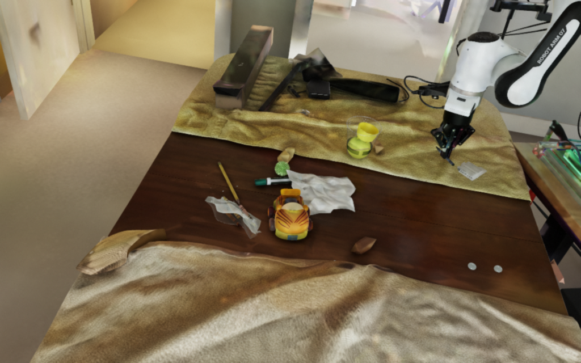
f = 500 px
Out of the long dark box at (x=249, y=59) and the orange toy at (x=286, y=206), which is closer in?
orange toy
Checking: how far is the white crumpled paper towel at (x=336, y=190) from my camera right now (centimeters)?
128.0
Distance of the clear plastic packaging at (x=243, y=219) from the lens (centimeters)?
110.2
